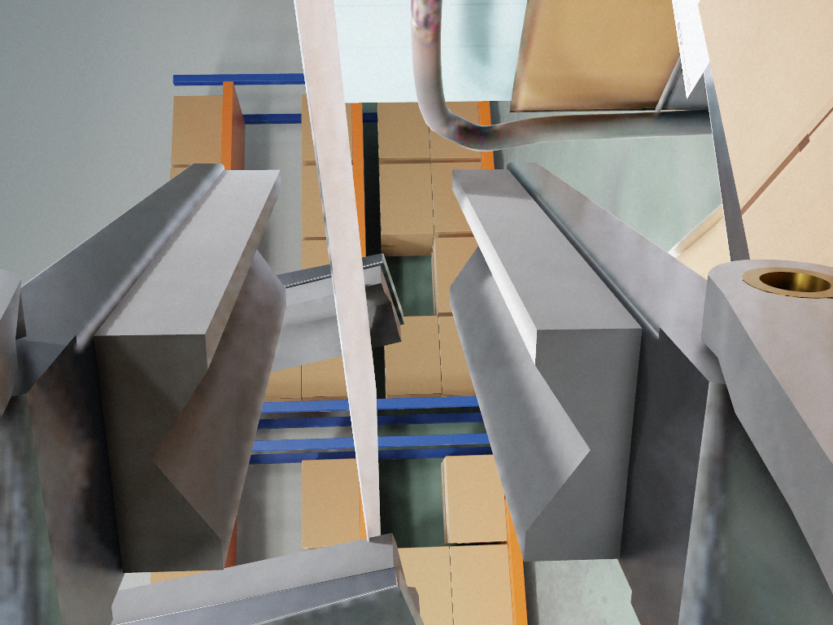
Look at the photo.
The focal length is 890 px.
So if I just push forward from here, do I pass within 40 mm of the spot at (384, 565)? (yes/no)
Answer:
No.
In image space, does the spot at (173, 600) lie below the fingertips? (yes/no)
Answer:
Yes.
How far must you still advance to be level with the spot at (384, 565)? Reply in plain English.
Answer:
Measured along the approach axis, the fingertips are short of the spot at (384, 565) by 10 mm.
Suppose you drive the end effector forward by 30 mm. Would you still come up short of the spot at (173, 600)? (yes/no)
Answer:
No.
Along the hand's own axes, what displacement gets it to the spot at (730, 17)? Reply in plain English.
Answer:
Seen from the gripper's frame, the fingertips reach the spot at (730, 17) by moving 140 mm right, 23 mm up and 232 mm forward.
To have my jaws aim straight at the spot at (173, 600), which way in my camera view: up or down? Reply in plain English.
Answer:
In image space, the end effector points at the spot at (173, 600) after moving down.
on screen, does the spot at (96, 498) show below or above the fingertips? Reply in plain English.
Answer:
The spot at (96, 498) appears below the fingertips in the picture.
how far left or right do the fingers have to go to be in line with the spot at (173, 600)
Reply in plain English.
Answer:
The lateral move that lines the hand up with the spot at (173, 600) is 35 mm left.
